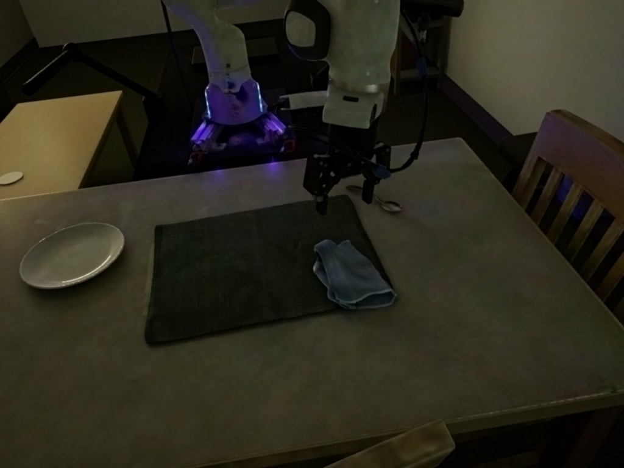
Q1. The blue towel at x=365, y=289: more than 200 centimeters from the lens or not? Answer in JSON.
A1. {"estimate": false}

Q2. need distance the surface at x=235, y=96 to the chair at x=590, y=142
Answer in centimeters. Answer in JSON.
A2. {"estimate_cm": 84.0}

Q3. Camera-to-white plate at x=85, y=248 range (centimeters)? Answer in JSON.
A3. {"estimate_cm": 96.4}

